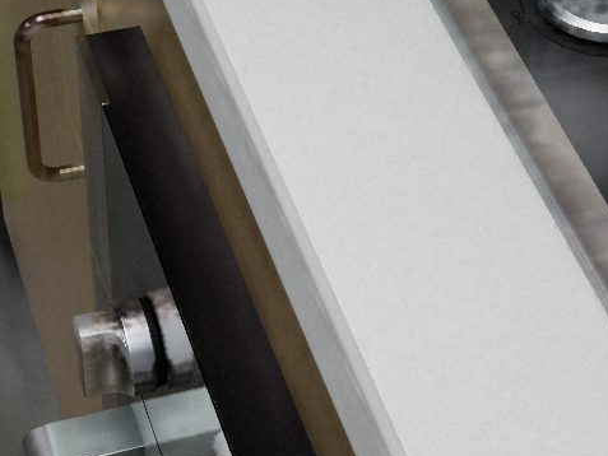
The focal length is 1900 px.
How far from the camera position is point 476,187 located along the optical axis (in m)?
0.501

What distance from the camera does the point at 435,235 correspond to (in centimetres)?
48.8

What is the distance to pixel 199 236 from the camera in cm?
67.9

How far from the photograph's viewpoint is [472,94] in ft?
1.729

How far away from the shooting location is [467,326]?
466 mm

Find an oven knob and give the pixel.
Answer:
[115, 357]

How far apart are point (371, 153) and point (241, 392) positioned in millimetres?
146

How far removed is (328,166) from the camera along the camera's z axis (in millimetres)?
505

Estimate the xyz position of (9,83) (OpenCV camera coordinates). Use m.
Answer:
(-0.201, -0.099, 1.308)

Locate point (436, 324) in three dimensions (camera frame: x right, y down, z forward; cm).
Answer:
(3.3, 2.4, 46.6)

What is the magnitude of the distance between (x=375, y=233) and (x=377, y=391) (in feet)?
0.173

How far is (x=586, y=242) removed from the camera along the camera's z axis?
48.1 centimetres

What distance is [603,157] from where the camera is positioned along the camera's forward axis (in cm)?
50.3
